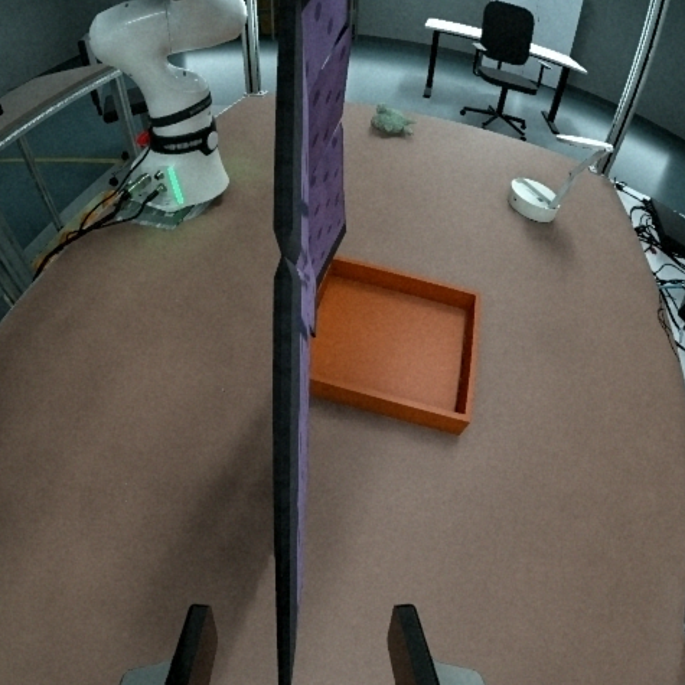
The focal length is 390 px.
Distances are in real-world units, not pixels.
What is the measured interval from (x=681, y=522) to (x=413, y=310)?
21.29 inches

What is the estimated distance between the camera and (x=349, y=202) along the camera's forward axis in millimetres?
734

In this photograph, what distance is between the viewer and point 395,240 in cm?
67.4

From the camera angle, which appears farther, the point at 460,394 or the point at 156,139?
the point at 156,139

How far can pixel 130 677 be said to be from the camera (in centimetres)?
6.5

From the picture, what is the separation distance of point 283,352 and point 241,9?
25.08 inches

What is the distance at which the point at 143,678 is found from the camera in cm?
6.5

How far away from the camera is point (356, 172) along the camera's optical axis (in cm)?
80.8

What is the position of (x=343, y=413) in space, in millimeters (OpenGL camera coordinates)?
(2, -86, -474)

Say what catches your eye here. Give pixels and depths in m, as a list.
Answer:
- white desk lamp (529, 201): 0.736 m
- green plush toy (397, 124): 0.912 m
- shorts (316, 116): 0.174 m

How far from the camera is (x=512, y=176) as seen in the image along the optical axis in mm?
873

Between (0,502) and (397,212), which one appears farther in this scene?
(397,212)

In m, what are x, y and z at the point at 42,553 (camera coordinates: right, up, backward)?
(-0.345, -0.252, -0.320)

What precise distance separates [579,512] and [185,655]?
0.496 m

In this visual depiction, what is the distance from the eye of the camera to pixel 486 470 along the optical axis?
44.0cm

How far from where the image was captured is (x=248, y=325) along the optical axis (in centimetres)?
54.1

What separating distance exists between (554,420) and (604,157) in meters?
0.941

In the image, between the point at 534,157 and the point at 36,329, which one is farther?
the point at 534,157
